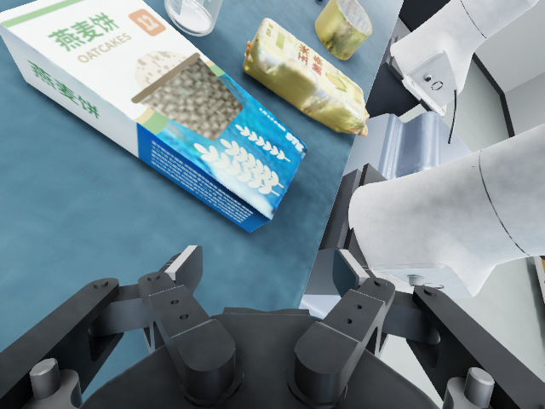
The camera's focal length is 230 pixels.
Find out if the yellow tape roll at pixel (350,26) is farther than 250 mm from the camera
Yes.
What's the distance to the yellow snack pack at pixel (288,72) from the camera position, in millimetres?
Roughly 279 mm from the viewpoint.
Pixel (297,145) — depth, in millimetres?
I'd estimate 233 mm.
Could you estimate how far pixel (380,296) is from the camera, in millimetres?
Depth: 92 mm.
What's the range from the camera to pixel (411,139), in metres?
0.515 m from the camera.
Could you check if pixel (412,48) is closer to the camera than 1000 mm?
Yes.
